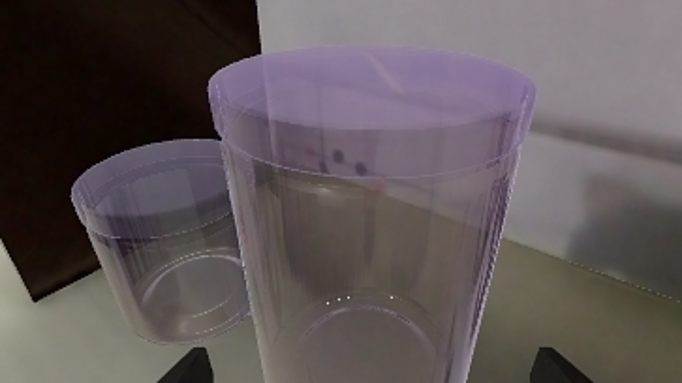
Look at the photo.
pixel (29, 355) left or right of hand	left
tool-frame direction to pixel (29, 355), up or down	down
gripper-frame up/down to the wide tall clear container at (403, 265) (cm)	up by 3.0
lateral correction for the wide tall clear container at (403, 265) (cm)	right by 0.7
